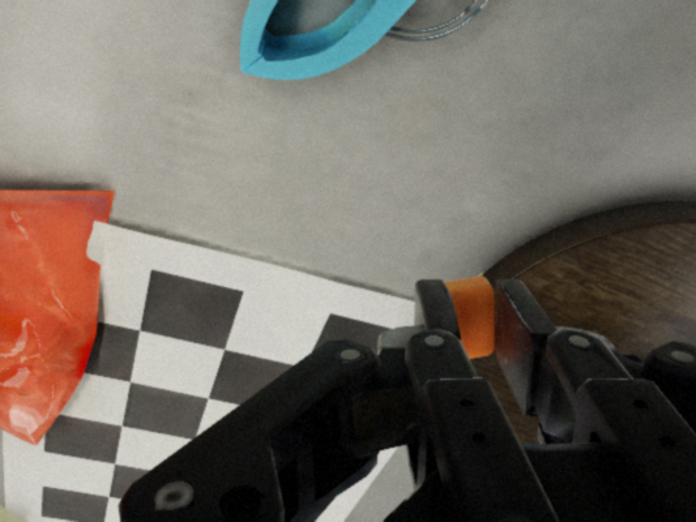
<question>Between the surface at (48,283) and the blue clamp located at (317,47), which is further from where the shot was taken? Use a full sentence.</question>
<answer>Looking at the blue clamp located at (317,47) and the surface at (48,283), the one further back is the surface at (48,283).</answer>
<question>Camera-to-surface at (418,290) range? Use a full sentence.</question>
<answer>From the lens, the surface at (418,290) is about 0.16 m away.</answer>
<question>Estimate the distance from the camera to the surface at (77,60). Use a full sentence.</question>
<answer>The surface at (77,60) has a depth from the camera of 0.19 m.</answer>
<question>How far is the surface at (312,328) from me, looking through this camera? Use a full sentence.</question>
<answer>In camera coordinates, the surface at (312,328) has a depth of 0.27 m.</answer>
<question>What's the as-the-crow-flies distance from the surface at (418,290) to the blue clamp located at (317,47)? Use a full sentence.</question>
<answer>The Euclidean distance from the surface at (418,290) to the blue clamp located at (317,47) measures 0.09 m.</answer>
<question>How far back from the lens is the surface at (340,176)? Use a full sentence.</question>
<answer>From the lens, the surface at (340,176) is about 0.22 m away.</answer>
